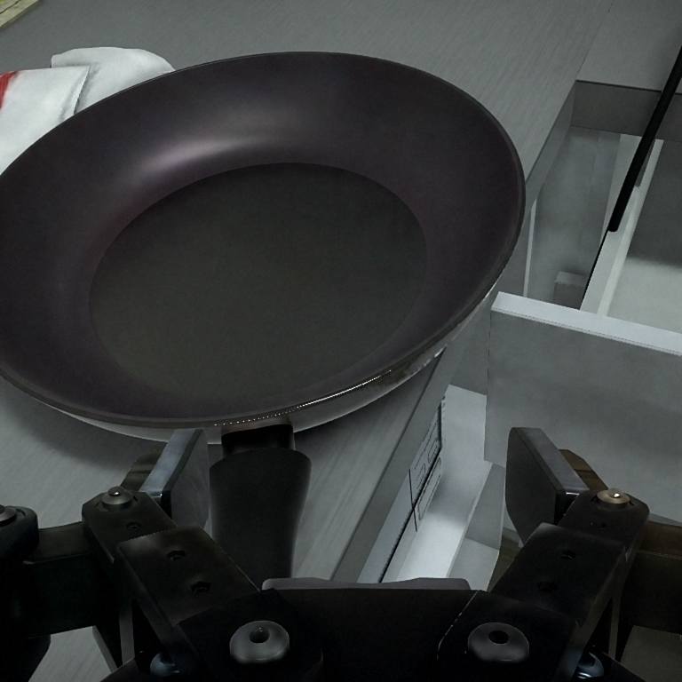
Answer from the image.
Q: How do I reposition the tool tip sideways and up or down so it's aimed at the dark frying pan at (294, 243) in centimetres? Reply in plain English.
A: The end effector points straight at the dark frying pan at (294, 243) after shifting 3.3 cm to the left and 2.2 cm up.
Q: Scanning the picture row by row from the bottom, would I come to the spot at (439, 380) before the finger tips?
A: No.
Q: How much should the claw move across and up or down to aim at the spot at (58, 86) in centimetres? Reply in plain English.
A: Lining the jaws up with the spot at (58, 86) requires a translation of 20.2 cm to the left and 12.2 cm up.
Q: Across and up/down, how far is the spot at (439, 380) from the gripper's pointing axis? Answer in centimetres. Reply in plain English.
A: Aligning the claw with the spot at (439, 380) in the gripper's own frame takes 4.9 cm to the right and 4.5 cm down.
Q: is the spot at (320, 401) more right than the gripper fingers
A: no
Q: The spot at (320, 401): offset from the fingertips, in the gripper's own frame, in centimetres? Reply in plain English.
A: The hand-frame displacement from the fingertips to the spot at (320, 401) is 1.3 cm to the left, 2.6 cm down and 12.3 cm forward.
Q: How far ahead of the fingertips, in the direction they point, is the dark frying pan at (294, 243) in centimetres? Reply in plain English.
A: The approach-axis offset between the TCP and the dark frying pan at (294, 243) is 28.9 cm.
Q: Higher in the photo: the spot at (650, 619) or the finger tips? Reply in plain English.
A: The finger tips are higher in the photo.
